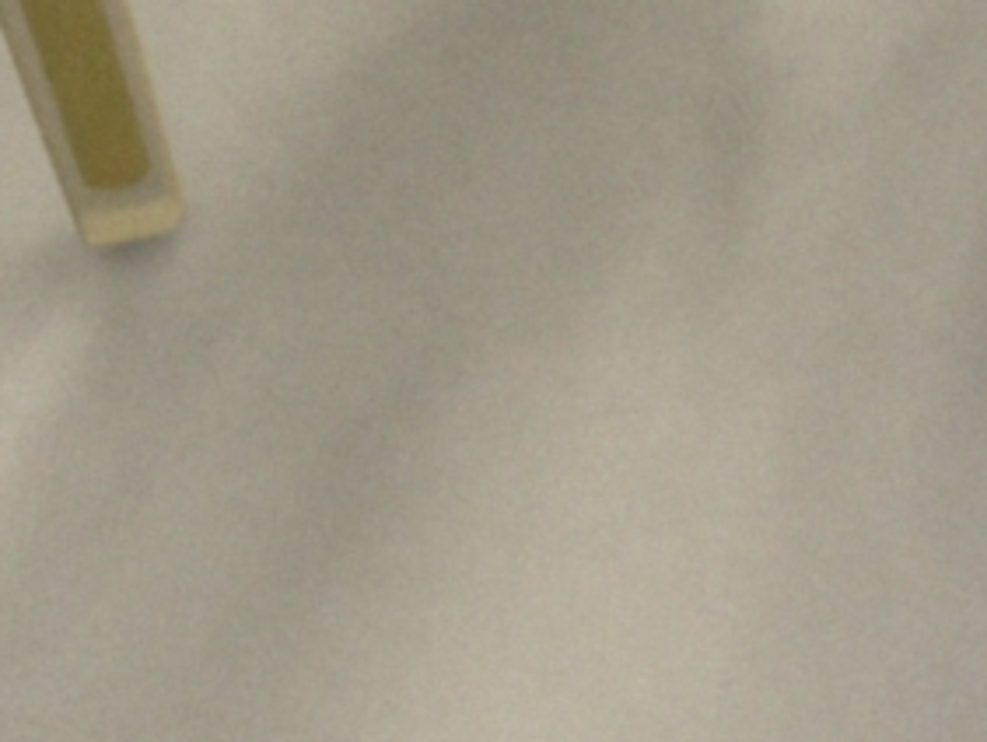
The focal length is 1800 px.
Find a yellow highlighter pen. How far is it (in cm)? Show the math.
Pixel: (89, 22)
Edges: (25, 92), (143, 57)
Apparent span = sqrt((143 - 25)**2 + (92 - 57)**2) = 123 px
Actual span ~ 2.3 cm
Distance from the camera = focal length * actual span / apparent span = 1800 * 2.3 / 123 = 33.7 cm
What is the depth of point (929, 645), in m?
0.272
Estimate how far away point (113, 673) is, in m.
0.288
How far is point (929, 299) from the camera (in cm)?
32.4
